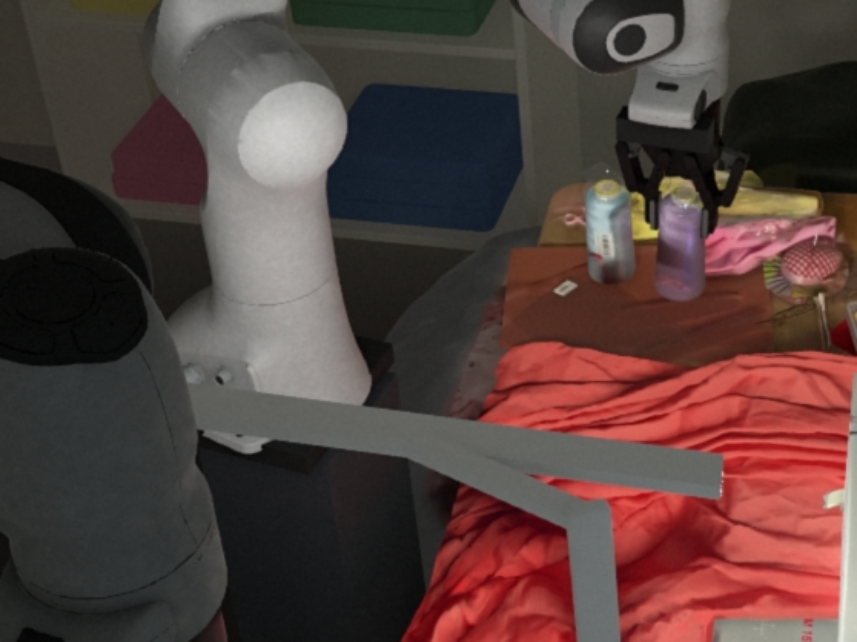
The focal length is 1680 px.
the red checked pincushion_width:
7 centimetres.
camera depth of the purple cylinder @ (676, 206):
172 centimetres.
